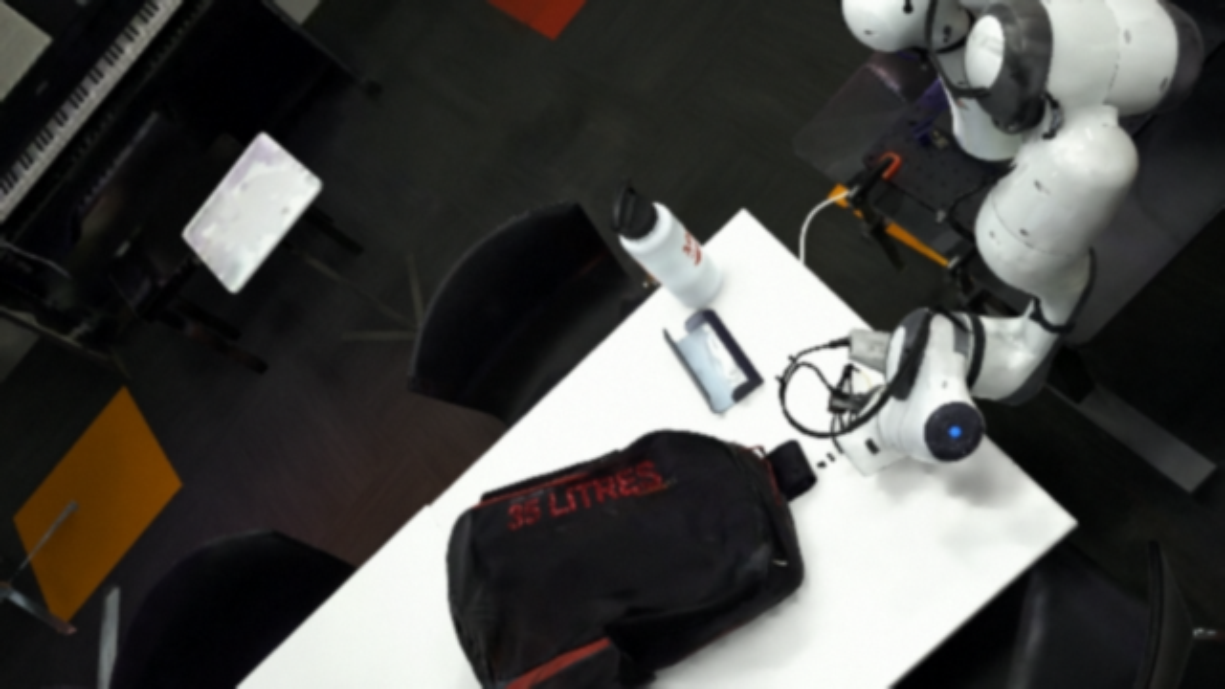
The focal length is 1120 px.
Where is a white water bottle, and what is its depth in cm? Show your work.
Location: (678, 245)
Edge pixels: (655, 279), (694, 240)
Size in the image = √((694 − 655)² + (279 − 240)²) = 55 px
True size ≈ 8.7 cm
Distance = focal length × true size ÷ size in the image = 1120 × 8.7 ÷ 55 = 177.2 cm
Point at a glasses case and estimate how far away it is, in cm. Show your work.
Location: (699, 366)
Edge pixels: (687, 374), (736, 341)
Size in the image = √((736 − 687)² + (374 − 341)²) = 59 px
True size ≈ 9.7 cm
Distance = focal length × true size ÷ size in the image = 1120 × 9.7 ÷ 59 = 184.1 cm
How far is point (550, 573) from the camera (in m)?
1.61
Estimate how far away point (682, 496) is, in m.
1.58
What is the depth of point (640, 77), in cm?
324.4
